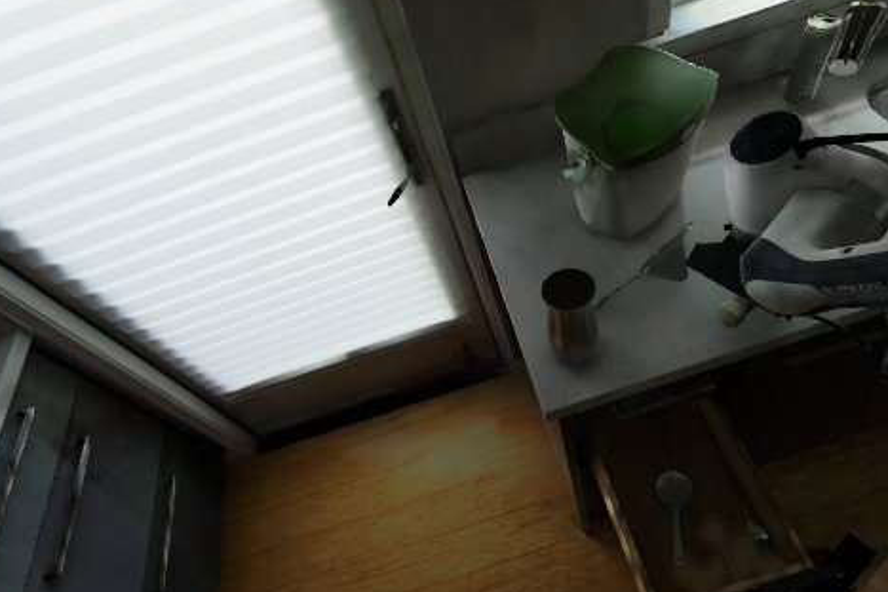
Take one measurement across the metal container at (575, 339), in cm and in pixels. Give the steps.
Actual size ≈ 7.2 cm
Edges: (547, 320), (596, 315)
Size in pixels = sqrt((596 - 547)^2 + (320 - 315)^2) = 49 px
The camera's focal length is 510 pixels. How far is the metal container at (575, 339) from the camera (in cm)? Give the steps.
Depth = focal length * actual size / size in pixels = 510 * 7.2 / 49 = 74.9 cm
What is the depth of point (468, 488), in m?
1.710
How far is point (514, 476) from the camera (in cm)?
170.1
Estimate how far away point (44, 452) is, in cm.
117.4
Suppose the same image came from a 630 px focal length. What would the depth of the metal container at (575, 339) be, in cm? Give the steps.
Depth = focal length * actual size / size in pixels = 630 * 7.2 / 49 = 92.6 cm
